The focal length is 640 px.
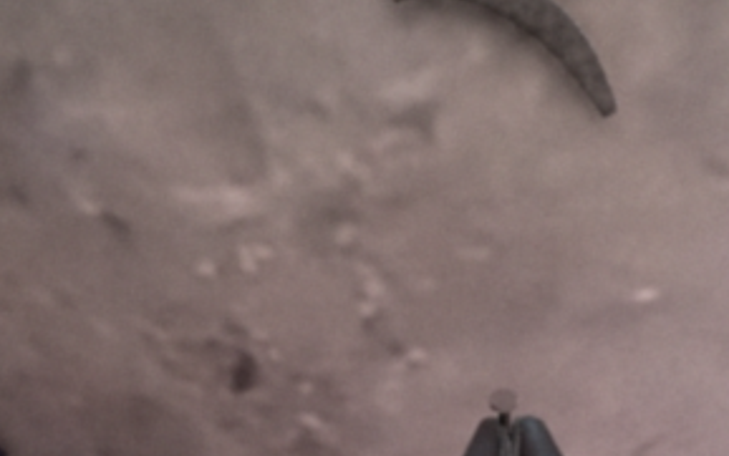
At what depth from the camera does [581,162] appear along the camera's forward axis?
12.9 cm

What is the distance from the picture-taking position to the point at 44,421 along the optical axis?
0.191 m

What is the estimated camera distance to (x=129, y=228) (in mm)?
159

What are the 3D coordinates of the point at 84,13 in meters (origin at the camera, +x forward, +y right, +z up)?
(0.139, -0.051, 0.041)

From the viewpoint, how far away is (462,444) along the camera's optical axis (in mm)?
168

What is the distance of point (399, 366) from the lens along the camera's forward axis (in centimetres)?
16.1

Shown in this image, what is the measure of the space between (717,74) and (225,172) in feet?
0.346

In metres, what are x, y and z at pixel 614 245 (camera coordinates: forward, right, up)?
(0.135, 0.058, -0.004)

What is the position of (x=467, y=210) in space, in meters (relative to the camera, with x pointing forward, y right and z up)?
(0.139, 0.025, 0.004)

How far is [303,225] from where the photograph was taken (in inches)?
5.89

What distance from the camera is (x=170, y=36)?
137 millimetres

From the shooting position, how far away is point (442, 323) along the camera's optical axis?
0.503 feet

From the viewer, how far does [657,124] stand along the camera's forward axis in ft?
0.401
